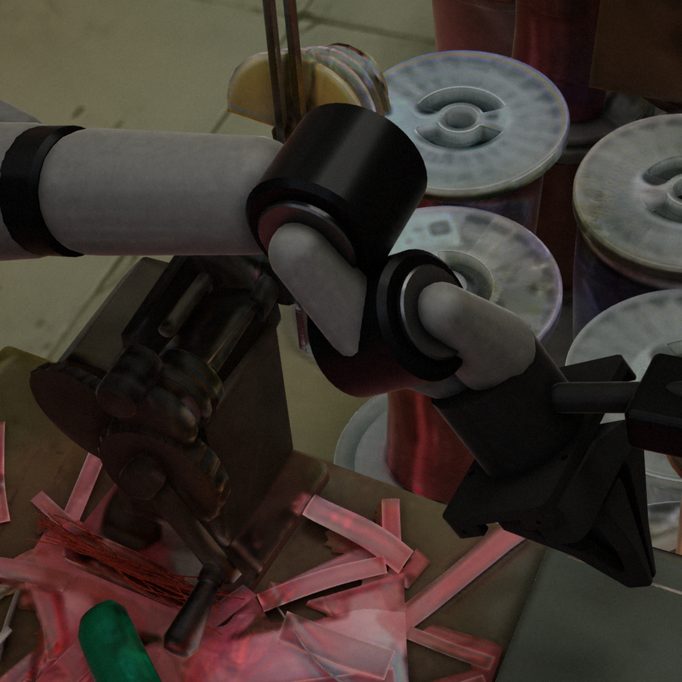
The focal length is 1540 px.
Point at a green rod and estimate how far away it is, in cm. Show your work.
Position in the image: (111, 663)
Edge pixels: (87, 664), (140, 637)
Size in pixels = √((140 − 87)² + (664 − 637)²) = 59 px
Actual size ≈ 3.1 cm
Distance from the camera = focal length × actual size / size in pixels = 1540 × 3.1 / 59 = 80.9 cm
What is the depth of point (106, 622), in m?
0.816
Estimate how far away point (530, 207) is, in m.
1.466
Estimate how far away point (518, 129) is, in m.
1.418
